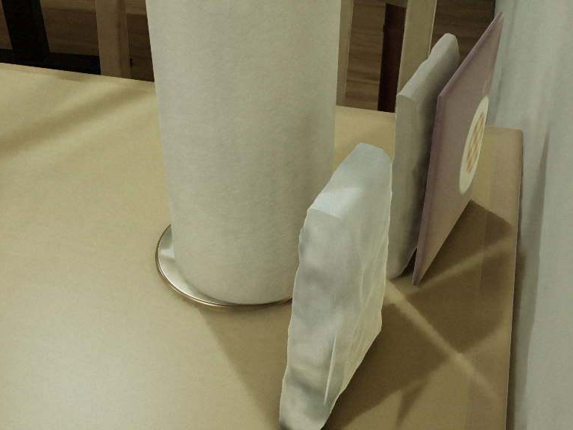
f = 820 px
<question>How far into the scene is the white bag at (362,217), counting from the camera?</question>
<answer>Approx. 51.6 cm.</answer>
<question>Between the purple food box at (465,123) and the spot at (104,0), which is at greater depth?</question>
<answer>The spot at (104,0).</answer>
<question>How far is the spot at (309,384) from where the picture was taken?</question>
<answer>Approx. 57.4 cm.</answer>
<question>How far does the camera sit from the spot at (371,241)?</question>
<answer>Approx. 53.3 cm.</answer>
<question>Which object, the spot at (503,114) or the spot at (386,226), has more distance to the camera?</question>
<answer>The spot at (503,114).</answer>
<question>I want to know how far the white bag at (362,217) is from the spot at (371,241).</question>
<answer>Approx. 2.4 cm.</answer>
